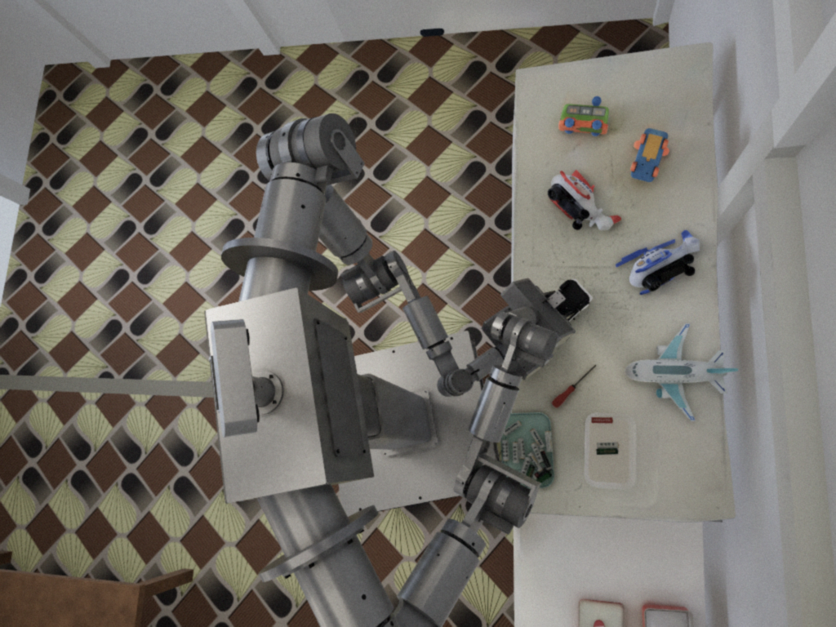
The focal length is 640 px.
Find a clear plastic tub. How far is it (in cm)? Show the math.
Pixel: (618, 472)
Endpoints: (610, 413), (610, 489)
Span in pixels = 489 - 413 = 76 px
Real span ≈ 17.4 cm
Distance from the camera = focal length · real span / span in pixels = 640 · 17.4 / 76 = 146.5 cm
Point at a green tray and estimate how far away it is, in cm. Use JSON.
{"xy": [535, 417], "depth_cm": 156.9}
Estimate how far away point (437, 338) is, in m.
1.519
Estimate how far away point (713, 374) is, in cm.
146.1
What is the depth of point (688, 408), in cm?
147.4
